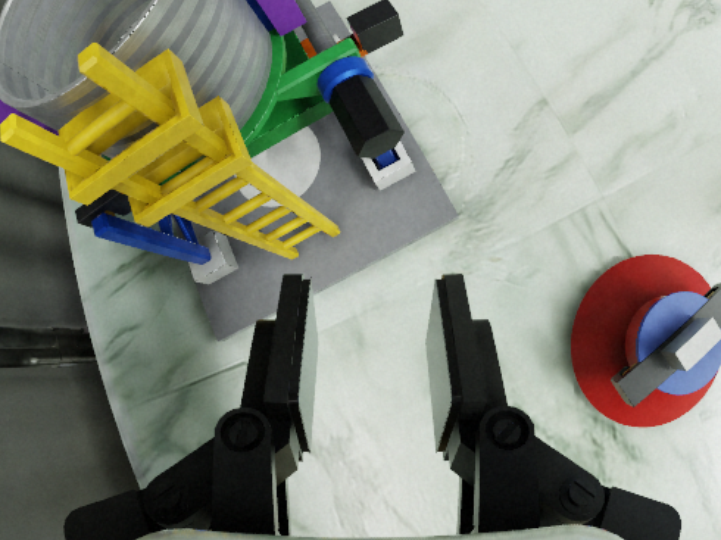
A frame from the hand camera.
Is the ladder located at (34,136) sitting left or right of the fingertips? Left.
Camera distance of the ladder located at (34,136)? 124 mm.
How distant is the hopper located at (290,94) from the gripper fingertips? 140 mm.
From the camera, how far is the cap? 247 mm.
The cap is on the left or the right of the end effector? Right.
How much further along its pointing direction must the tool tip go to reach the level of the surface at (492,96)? 261 mm.
